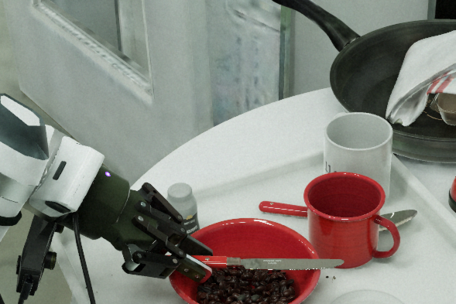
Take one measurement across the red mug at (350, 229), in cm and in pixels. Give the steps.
Real span ≈ 11.2 cm
Opposite edges: (333, 172), (362, 265)
Span in pixels = sqrt((362 - 333)^2 + (265 - 172)^2) = 97 px
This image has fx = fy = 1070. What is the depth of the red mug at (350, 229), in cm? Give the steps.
Distance from the camera = focal length * real span / span in pixels = 1070 * 11.2 / 97 = 123.5 cm
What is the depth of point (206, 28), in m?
2.03
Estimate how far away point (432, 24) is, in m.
1.55
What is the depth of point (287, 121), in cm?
148.2
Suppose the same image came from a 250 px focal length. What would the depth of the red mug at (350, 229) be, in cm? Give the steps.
Distance from the camera = focal length * real span / span in pixels = 250 * 11.2 / 97 = 28.9 cm
